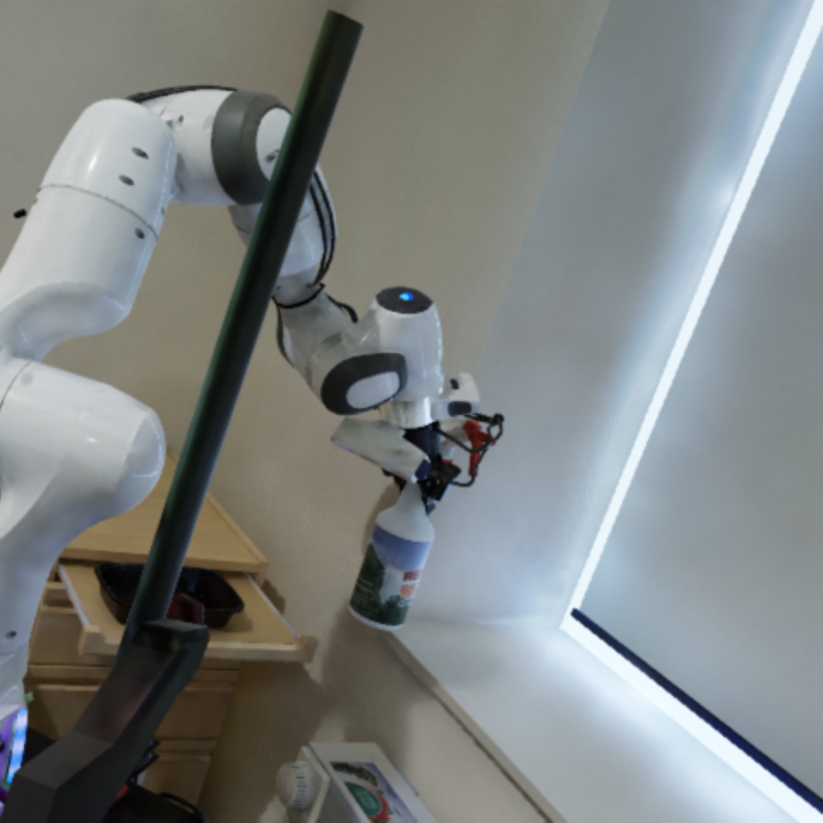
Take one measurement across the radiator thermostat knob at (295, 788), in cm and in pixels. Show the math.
Real size ≈ 5.9 cm
Edge pixels: (295, 763), (295, 807)
Size in the image = 807 - 763 = 44 px
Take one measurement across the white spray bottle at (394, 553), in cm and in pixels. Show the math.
Real size ≈ 8.7 cm
Edge pixels: (367, 545), (425, 564)
Size in the image = sqrt((425 - 367)^2 + (564 - 545)^2) = 61 px
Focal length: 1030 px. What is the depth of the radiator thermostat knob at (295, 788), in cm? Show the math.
Distance = focal length * real size / size in the image = 1030 * 5.9 / 44 = 138.1 cm
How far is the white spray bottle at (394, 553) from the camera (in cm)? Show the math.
Distance = focal length * real size / size in the image = 1030 * 8.7 / 61 = 146.9 cm
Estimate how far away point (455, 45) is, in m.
1.714
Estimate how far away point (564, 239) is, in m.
1.510
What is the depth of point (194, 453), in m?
0.575
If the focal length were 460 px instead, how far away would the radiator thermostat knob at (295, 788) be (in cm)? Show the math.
Distance = focal length * real size / size in the image = 460 * 5.9 / 44 = 61.7 cm
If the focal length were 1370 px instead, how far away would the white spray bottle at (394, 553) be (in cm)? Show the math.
Distance = focal length * real size / size in the image = 1370 * 8.7 / 61 = 195.4 cm
